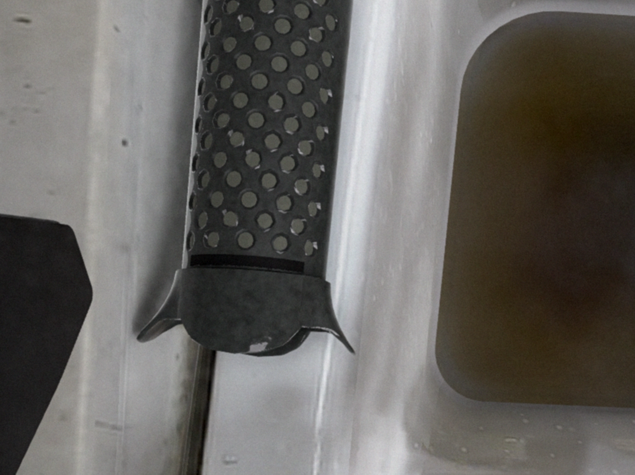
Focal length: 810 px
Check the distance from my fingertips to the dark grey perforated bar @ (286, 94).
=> 146mm
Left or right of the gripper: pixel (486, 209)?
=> right
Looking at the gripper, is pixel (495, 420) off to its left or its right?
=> right
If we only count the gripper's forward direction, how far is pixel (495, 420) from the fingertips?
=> 187mm
